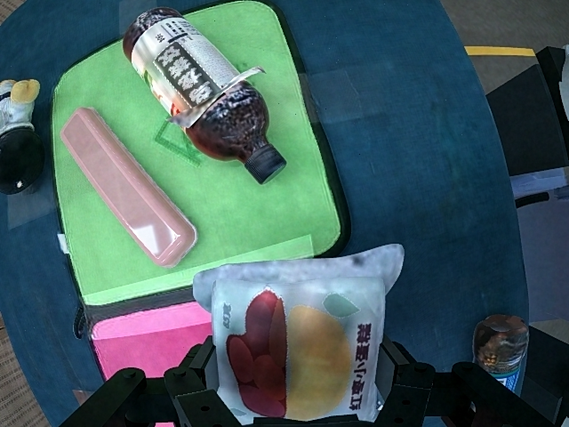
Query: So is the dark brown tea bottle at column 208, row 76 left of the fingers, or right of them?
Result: Left
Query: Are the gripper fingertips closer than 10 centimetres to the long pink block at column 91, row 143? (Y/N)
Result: N
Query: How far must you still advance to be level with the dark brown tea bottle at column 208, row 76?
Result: 5.3 centimetres
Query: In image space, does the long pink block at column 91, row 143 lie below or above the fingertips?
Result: Above
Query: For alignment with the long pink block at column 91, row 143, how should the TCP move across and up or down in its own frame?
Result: Left 19.2 centimetres, then up 13.8 centimetres
